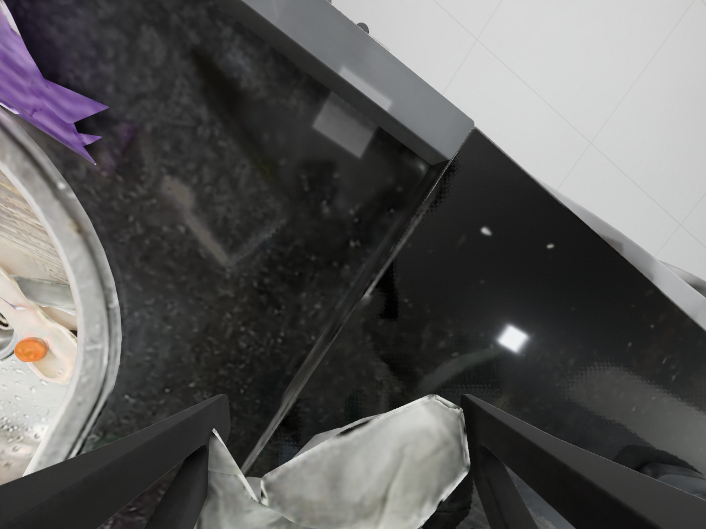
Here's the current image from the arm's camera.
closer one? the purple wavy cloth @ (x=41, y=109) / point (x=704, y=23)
The purple wavy cloth @ (x=41, y=109).

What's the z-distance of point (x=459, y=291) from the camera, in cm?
About 13.1 centimeters.

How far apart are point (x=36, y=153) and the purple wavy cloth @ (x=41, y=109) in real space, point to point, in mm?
About 20 millimeters.

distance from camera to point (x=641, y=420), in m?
About 0.164 meters.

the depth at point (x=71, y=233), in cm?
About 12.1 centimeters.

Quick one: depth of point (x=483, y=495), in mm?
About 76 millimeters.

